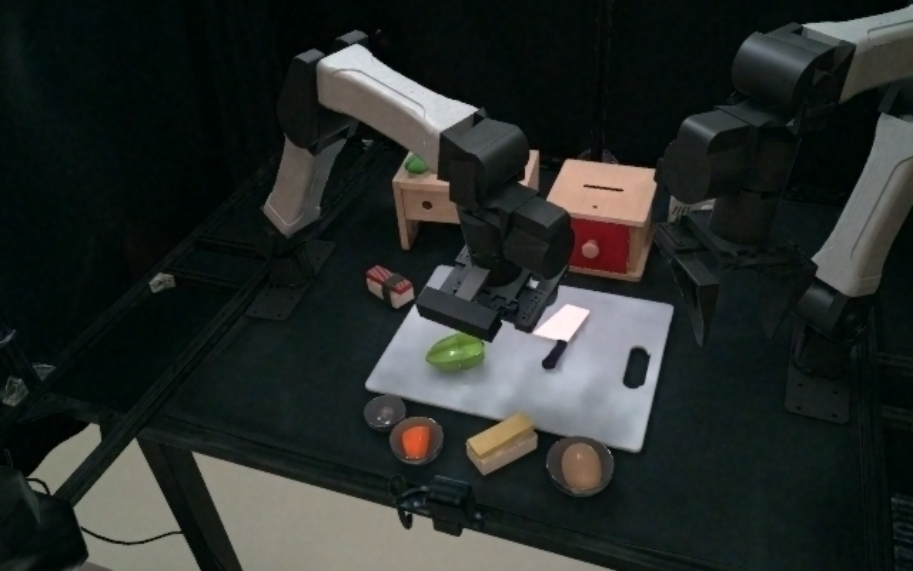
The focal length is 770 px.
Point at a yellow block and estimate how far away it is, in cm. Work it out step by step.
Location: (485, 446)
Edge pixels: (472, 451), (530, 419)
Size in pixels = √((530 − 472)² + (451 − 419)²) = 66 px
Physical size ≈ 8.0 cm
Distance = focal length × physical size / size in pixels = 770 × 8.0 / 66 = 93.3 cm
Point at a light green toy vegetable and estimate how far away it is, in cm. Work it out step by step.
Location: (467, 357)
Edge pixels: (427, 351), (484, 351)
Size in pixels = 484 − 427 = 57 px
Physical size ≈ 7.4 cm
Distance = focal length × physical size / size in pixels = 770 × 7.4 / 57 = 100.0 cm
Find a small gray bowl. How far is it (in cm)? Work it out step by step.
Location: (385, 414)
Edge pixels: (364, 413), (404, 413)
Size in pixels = 404 − 364 = 40 px
Physical size ≈ 5.0 cm
Distance = focal length × physical size / size in pixels = 770 × 5.0 / 40 = 96.2 cm
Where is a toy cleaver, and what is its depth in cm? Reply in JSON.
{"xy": [561, 330], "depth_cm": 105.2}
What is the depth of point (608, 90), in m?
1.303
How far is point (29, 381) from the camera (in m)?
1.008
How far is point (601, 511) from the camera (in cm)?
83.8
